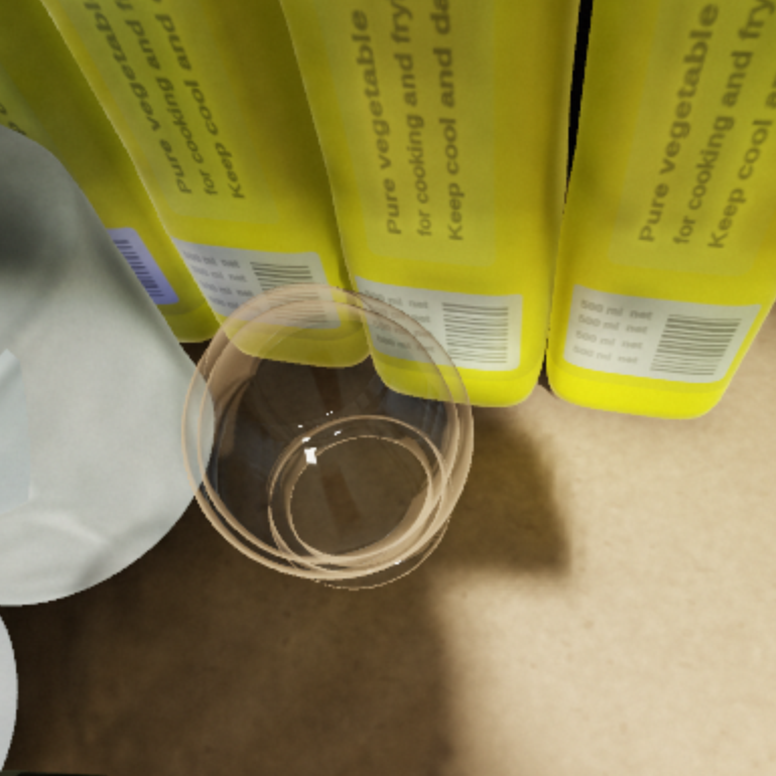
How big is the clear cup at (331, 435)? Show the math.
Physical size ≈ 6.8 cm
Opposite edges: (191, 380), (463, 488)
Apparent size = √((463 − 191)² + (488 − 380)²) = 293 px
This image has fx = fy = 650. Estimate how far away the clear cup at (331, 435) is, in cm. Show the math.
Depth = focal length × physical size ÷ apparent size = 650 × 6.8 ÷ 293 = 15.1 cm
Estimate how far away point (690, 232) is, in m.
0.148
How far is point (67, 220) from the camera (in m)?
0.150
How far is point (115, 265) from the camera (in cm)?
16.9
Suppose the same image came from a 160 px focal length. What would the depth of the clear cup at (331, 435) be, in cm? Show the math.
Depth = focal length × physical size ÷ apparent size = 160 × 6.8 ÷ 293 = 3.7 cm
